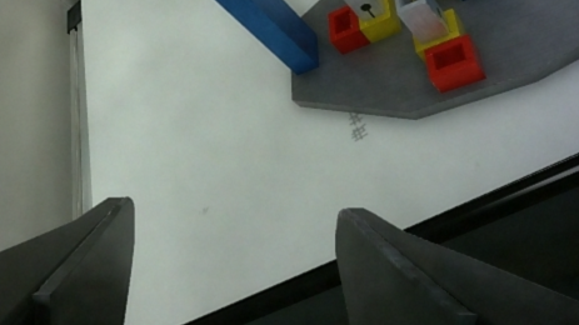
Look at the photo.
### What's the depth to the point at [143, 318], in mm? Reply in plain English.
The point at [143, 318] sits about 548 mm away.

### How far up or down in the gripper frame must the TCP shift to be aligned with the point at [143, 318], in mm? Reply in plain English.
About 187 mm down.

### Does the point at [143, 318] lie on the left-hand or right-hand side of the gripper? Reply in plain English.
Hmm, left.

### How far does the point at [275, 248] sit to either side of the jaws, in mm? Reply in plain English.
It comes to 46 mm right.

### How much more must the gripper move forward for its fingers to be level with the point at [275, 248], in mm? Reply in plain English.
The point at [275, 248] is 344 mm ahead.

